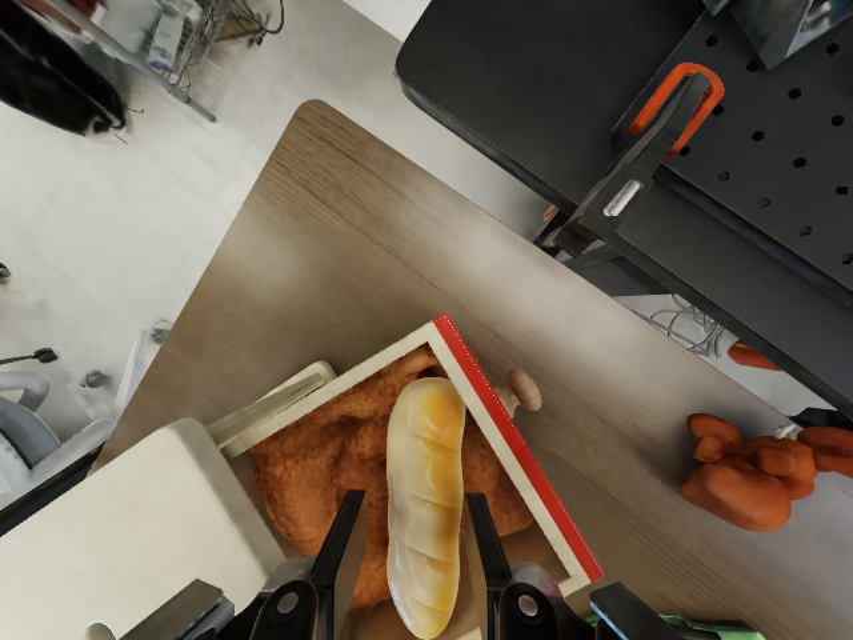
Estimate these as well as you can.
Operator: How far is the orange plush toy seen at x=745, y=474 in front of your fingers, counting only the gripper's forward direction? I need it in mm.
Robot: 33 mm
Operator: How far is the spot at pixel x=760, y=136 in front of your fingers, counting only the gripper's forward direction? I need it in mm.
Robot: 36 mm
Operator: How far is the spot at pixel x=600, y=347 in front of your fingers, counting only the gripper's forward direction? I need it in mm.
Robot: 69 mm
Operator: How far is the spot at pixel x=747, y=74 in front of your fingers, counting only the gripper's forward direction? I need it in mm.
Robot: 33 mm
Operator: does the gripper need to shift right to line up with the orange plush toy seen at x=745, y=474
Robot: Yes
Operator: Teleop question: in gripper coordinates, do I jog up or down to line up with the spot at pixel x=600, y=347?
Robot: Up
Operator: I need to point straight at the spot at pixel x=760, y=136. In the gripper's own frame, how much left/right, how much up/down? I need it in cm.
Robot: Right 18.5 cm, then up 17.5 cm
